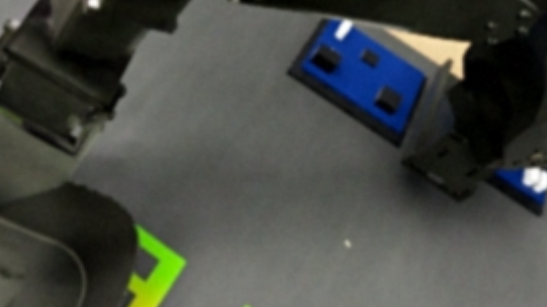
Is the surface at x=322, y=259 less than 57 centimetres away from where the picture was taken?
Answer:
yep
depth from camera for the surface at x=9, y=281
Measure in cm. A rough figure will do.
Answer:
about 21 centimetres
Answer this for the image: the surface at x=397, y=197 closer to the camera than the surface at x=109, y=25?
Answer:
nope
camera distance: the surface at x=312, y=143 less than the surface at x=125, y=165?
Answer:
nope
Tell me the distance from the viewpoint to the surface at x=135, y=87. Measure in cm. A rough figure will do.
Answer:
about 28 centimetres
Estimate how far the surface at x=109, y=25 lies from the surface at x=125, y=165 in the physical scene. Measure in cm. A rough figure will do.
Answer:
about 13 centimetres
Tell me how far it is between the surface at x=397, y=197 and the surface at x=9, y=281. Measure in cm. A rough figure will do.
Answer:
about 19 centimetres
